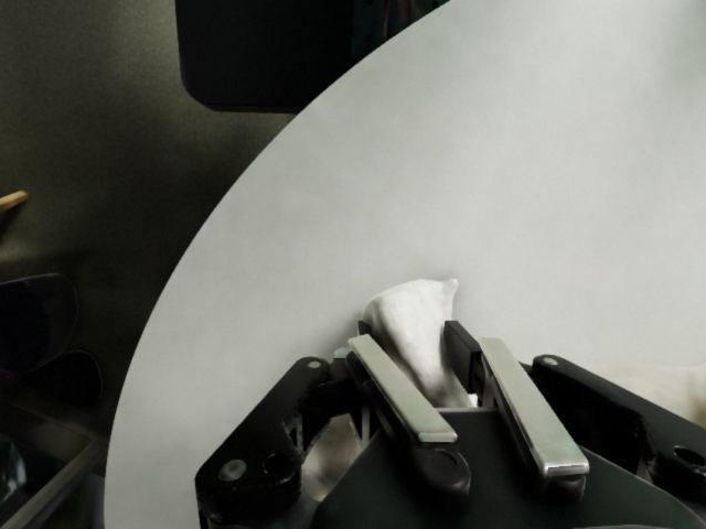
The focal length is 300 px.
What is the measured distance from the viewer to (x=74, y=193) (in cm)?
118.9

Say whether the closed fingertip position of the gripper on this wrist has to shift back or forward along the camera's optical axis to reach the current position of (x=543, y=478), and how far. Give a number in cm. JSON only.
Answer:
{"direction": "back", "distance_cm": 10.7}

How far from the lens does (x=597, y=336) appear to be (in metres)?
0.198

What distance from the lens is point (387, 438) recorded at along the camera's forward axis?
0.266 feet

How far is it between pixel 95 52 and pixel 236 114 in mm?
537

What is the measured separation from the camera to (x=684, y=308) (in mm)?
195

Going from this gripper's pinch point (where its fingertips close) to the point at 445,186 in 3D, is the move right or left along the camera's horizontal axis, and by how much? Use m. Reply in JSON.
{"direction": "right", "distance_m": 0.025}

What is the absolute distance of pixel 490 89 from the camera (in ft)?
0.541

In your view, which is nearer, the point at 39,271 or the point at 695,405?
the point at 695,405

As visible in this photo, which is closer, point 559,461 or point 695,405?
point 559,461

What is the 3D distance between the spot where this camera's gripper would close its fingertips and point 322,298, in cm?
5.6

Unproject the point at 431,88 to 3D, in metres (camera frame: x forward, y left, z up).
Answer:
(0.164, -0.044, 0.098)

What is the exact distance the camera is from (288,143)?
0.553ft

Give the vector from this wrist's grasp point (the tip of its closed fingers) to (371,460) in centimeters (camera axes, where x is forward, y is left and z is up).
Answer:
(-9.4, 2.6, -0.9)

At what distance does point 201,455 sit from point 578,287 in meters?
0.282

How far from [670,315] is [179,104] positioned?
4.704 ft

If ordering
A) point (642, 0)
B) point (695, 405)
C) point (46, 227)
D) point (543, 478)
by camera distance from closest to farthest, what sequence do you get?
1. point (543, 478)
2. point (642, 0)
3. point (695, 405)
4. point (46, 227)

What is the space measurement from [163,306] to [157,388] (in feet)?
0.193

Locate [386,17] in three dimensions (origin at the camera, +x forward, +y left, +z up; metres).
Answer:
(0.222, -0.025, 0.186)

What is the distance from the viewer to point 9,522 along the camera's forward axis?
1.054 metres

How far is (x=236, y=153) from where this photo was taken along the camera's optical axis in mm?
1171

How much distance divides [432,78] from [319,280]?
5.21 inches

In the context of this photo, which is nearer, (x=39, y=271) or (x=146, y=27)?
(x=146, y=27)

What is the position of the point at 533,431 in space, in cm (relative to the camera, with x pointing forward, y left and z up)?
(7.1, -4.4, -4.0)

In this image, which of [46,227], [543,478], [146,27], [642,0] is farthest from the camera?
[46,227]

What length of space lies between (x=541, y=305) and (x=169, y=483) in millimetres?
289

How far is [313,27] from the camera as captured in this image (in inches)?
9.47
